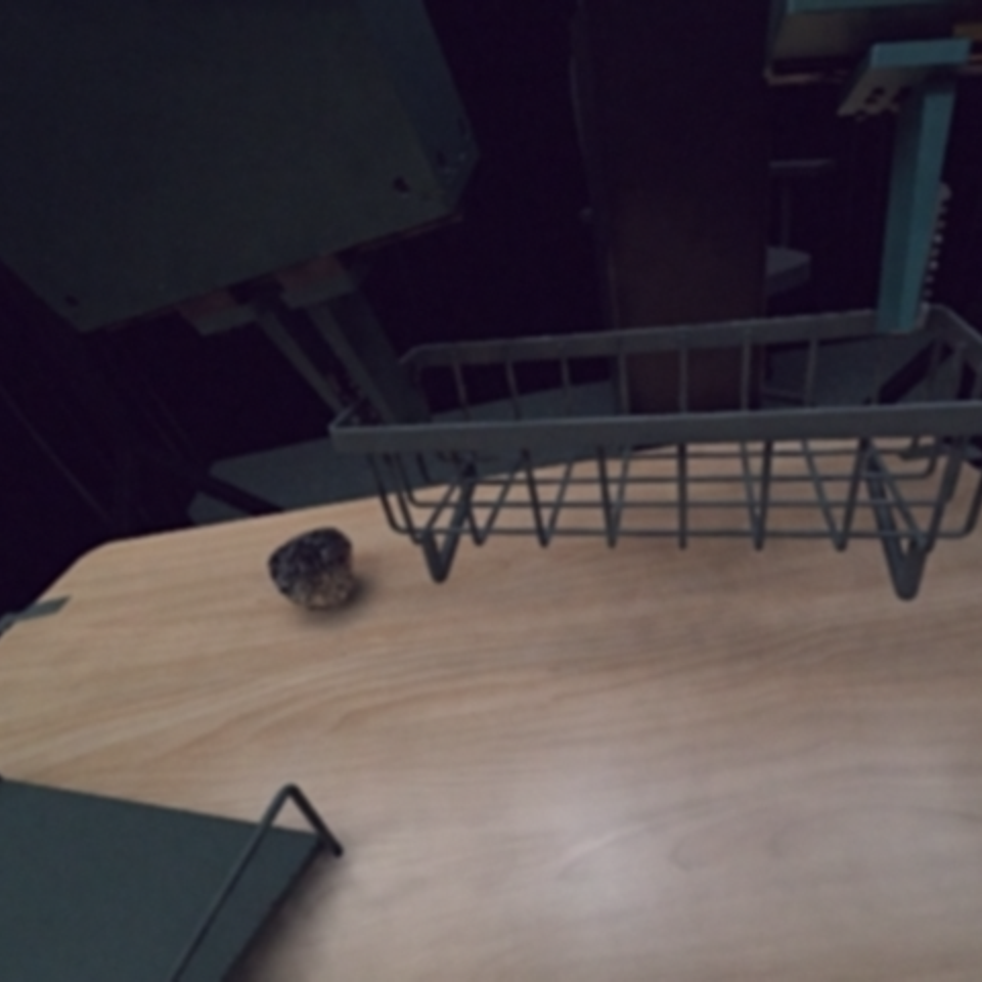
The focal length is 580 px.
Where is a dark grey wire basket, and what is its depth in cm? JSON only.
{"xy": [874, 418], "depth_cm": 16.9}
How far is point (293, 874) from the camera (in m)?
0.251
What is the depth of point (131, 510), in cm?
140.9
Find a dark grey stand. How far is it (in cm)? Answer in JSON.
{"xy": [95, 882], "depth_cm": 26.4}
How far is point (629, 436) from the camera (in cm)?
18.8
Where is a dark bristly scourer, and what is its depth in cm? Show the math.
Pixel: (330, 569)
Opposite edges: (303, 532), (325, 607)
Size in the image = sqrt((325 - 303)^2 + (607 - 532)^2) = 78 px
Physical size ≈ 5.8 cm
Depth = focal length * physical size / size in the image = 580 * 5.8 / 78 = 43.1 cm
